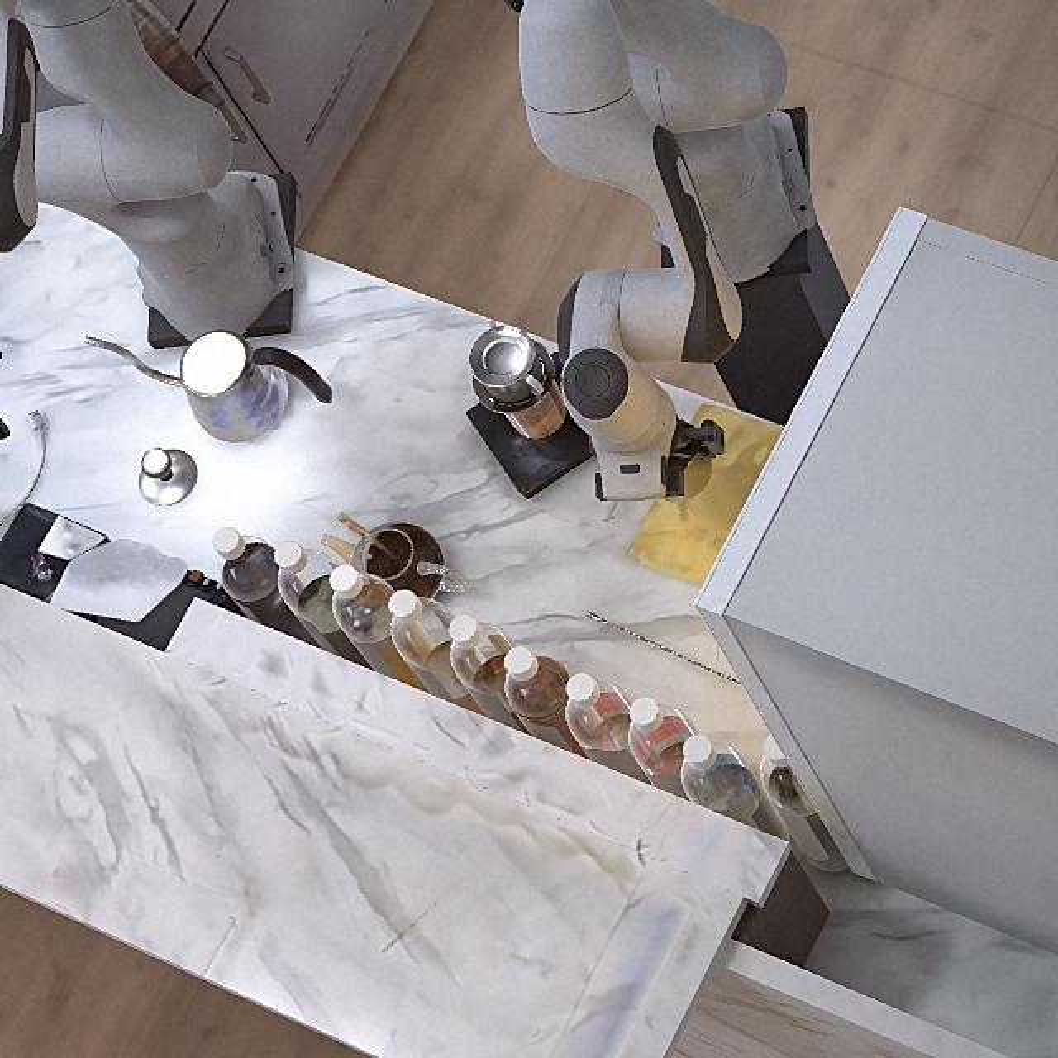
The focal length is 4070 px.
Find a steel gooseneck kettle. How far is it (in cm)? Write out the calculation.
Location: (242, 402)
Edges: (193, 412), (222, 329)
Apparent span = √((222 − 193)² + (412 − 329)²) = 88 px
Real span ≈ 10.5 cm
Distance from the camera = focal length × real span / apparent span = 4070 × 10.5 / 88 = 485.6 cm
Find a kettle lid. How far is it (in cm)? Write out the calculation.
Location: (157, 481)
Edges: (138, 476), (197, 476)
Apparent span = 197 − 138 = 59 px
Real span ≈ 7.2 cm
Distance from the camera = focal length × real span / apparent span = 4070 × 7.2 / 59 = 496.7 cm
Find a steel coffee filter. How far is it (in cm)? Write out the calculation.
Location: (528, 386)
Edges: (482, 403), (552, 358)
Apparent span = √((552 − 482)² + (403 − 358)²) = 83 px
Real span ≈ 9.2 cm
Distance from the camera = focal length × real span / apparent span = 4070 × 9.2 / 83 = 451.1 cm
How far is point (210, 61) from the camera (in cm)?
540.9
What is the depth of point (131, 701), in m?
4.373
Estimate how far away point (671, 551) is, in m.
4.520
